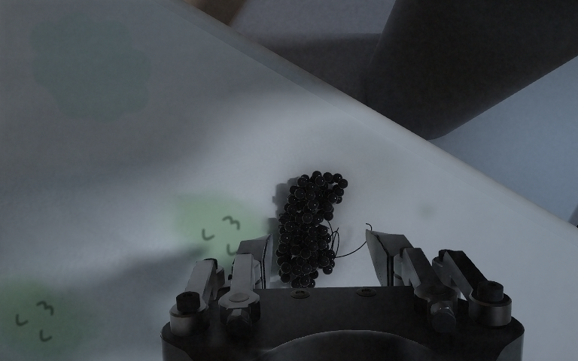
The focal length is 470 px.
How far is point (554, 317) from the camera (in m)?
0.279
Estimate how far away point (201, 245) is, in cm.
28.9
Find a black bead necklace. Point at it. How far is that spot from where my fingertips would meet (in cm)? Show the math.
Where the fingertips would meet: at (319, 236), depth ≈ 23.7 cm
Black bead necklace: at (296, 192), depth ≈ 27.2 cm
Forward = object depth - fingertip depth = 27.2 - 23.7 = 3.5 cm
Right of the fingertips ≈ -1.1 cm
Down from the fingertips ≈ -2.2 cm
Straight-line distance = sqrt(forward^2 + right^2 + down^2) = sqrt(3.5^2 + (-1.1)^2 + (-2.2)^2) = 4.3 cm
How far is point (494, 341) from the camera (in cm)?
11.1
